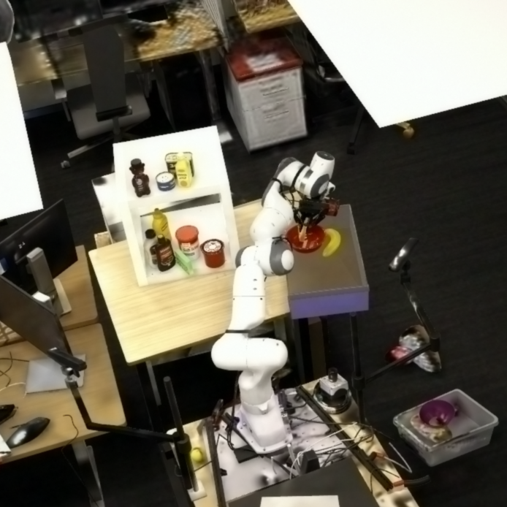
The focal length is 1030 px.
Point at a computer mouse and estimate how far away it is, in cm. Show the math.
Position in the image: (40, 422)
Endpoints: (8, 445), (48, 418)
Span in the image = √((48 − 8)² + (445 − 418)²) = 48 px
Physical span ≈ 17.7 cm
Distance = focal length × physical span ÷ span in the image = 1030 × 17.7 ÷ 48 = 379.8 cm
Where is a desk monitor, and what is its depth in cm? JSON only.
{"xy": [17, 303], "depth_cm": 385.0}
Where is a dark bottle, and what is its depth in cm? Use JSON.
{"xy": [164, 250], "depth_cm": 391.2}
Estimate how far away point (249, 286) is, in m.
3.401
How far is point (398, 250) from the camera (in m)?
5.541
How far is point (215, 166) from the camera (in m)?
3.801
